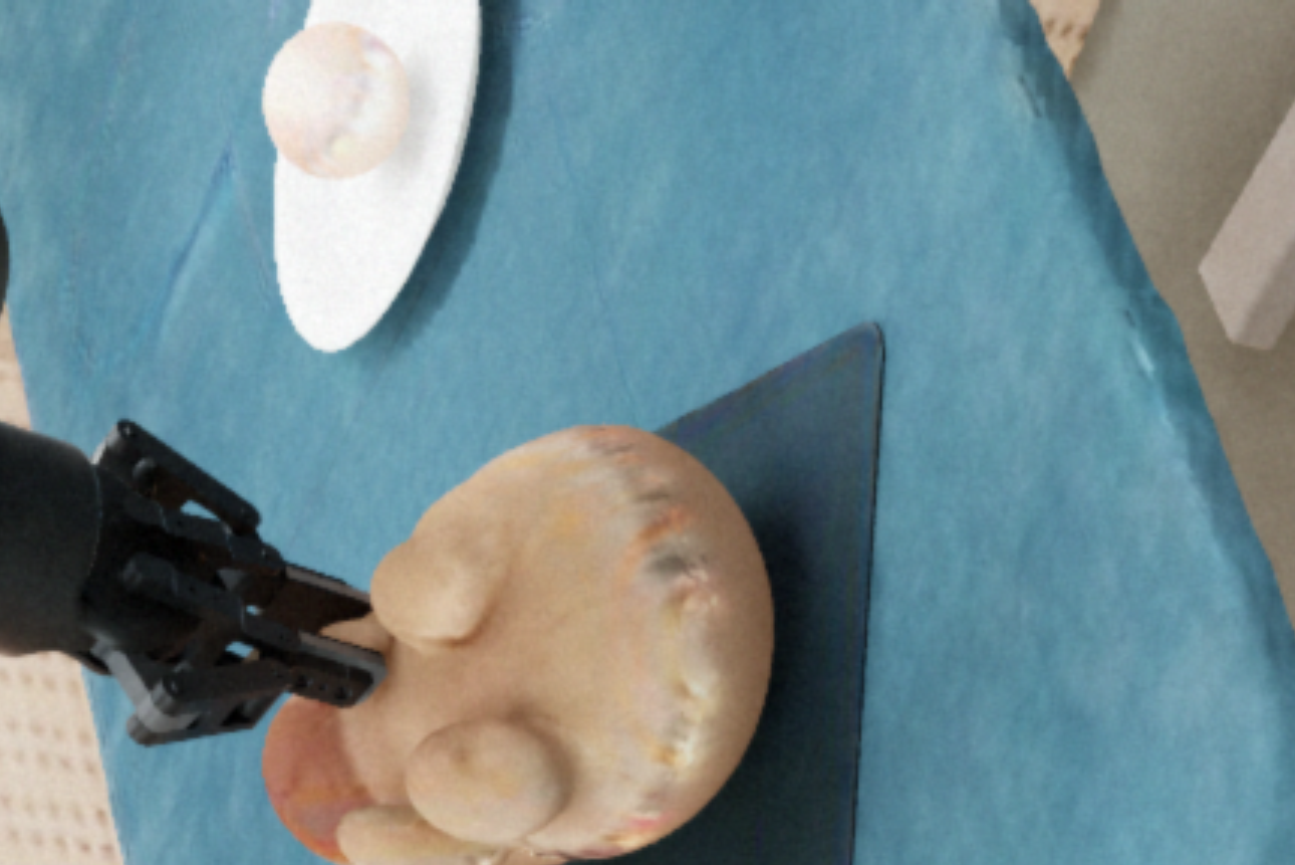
> What's the minimum gripper opening that fits around the peach coloured ball?
a: 0.06 meters b: 0.04 meters
a
